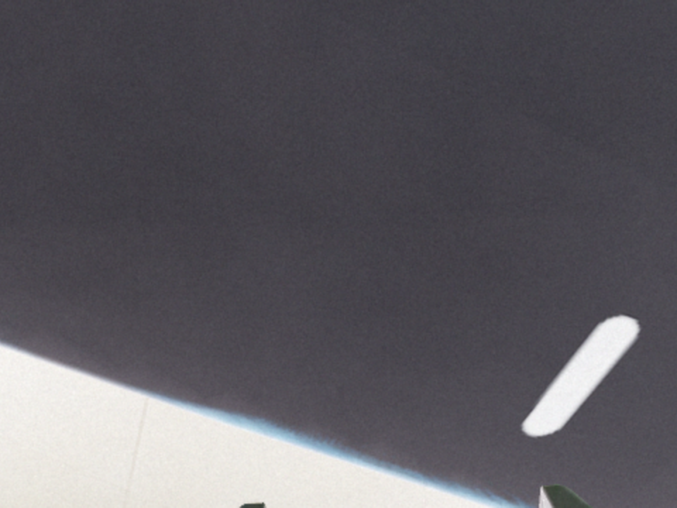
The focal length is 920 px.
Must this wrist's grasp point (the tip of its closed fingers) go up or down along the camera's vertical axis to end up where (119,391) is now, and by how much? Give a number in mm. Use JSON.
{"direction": "down", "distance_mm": 173}

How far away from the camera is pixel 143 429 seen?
145.2 centimetres

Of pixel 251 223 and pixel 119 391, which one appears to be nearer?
pixel 251 223

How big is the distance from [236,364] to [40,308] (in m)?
0.042

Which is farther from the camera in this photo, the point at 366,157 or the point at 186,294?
the point at 186,294

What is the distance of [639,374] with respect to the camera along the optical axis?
19.8 centimetres

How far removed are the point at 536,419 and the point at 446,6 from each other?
0.327 feet

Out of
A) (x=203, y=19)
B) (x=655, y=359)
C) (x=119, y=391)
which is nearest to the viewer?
(x=203, y=19)

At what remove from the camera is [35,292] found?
0.628 ft

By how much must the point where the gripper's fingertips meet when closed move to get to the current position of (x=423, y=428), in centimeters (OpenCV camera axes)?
(1.1, 0.5, 9.8)

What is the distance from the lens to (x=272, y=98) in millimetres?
163

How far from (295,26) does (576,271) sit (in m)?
0.074

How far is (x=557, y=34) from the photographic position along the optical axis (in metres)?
0.155

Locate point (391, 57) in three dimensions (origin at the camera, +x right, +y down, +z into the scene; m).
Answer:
(0.009, -0.034, 0.158)

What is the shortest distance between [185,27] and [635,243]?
0.094 metres

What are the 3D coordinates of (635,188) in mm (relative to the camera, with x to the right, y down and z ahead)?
(56, -12, 171)

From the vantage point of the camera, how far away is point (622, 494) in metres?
0.223

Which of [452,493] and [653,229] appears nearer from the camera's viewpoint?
[653,229]

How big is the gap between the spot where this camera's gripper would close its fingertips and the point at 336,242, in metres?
0.077

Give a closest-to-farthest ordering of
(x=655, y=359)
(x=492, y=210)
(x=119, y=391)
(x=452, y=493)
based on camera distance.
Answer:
1. (x=492, y=210)
2. (x=655, y=359)
3. (x=452, y=493)
4. (x=119, y=391)

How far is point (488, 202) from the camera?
6.85 inches

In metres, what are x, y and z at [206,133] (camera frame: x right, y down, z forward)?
(-0.024, -0.022, 0.168)

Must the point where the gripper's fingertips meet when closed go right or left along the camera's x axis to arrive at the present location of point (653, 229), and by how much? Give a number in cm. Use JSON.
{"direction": "right", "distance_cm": 5.3}

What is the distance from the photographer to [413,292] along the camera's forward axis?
0.615ft

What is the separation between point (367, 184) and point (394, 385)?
0.052 metres

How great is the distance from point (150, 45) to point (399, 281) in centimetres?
6.6

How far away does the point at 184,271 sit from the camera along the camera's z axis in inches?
7.33
